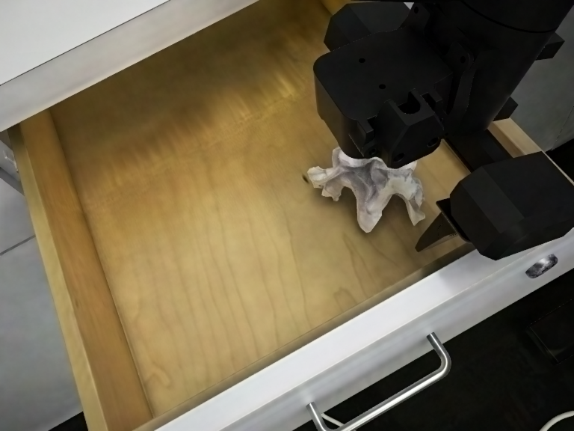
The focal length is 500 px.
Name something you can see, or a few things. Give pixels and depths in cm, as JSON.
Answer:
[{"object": "white paper", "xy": [373, 190], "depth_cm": 41.7}]

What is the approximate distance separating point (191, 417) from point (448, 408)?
0.837 metres

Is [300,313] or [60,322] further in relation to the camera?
[300,313]

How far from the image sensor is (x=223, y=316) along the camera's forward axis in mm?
424

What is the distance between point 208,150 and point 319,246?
0.160 meters

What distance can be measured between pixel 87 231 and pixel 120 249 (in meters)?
0.039

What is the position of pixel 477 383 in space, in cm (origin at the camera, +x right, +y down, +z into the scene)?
(38.2, 33.7, 99.8)

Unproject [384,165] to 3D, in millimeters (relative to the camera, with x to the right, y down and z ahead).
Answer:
(78, -40, 397)

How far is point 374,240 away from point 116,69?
0.850 ft

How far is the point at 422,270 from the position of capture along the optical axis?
0.327 meters

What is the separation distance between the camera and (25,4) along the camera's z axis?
0.410 metres

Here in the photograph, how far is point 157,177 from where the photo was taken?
0.502 meters

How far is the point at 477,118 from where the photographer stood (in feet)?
0.859

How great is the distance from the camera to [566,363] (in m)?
0.985

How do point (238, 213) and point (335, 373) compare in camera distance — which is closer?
point (335, 373)

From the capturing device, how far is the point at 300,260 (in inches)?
17.14

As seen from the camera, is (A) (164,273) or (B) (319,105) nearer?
(B) (319,105)

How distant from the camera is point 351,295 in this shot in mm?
413
